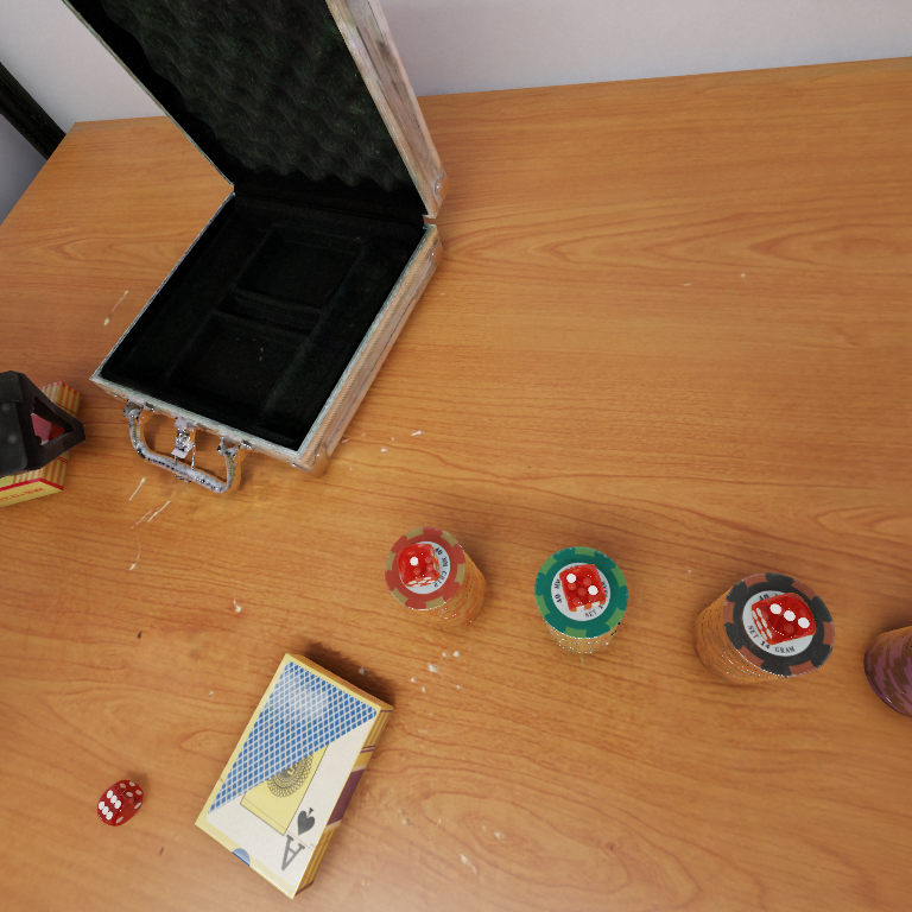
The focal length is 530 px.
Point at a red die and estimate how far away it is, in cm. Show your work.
Location: (411, 565)
Edges: (413, 545), (423, 585)
Apparent size = sqrt((423 - 413)^2 + (585 - 545)^2) = 41 px
Real size: about 1.9 cm
Distance from the camera = focal length * real size / apparent size = 530 * 1.9 / 41 = 24.6 cm
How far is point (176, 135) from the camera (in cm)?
58.7
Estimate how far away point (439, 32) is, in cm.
47.4
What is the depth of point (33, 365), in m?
0.477
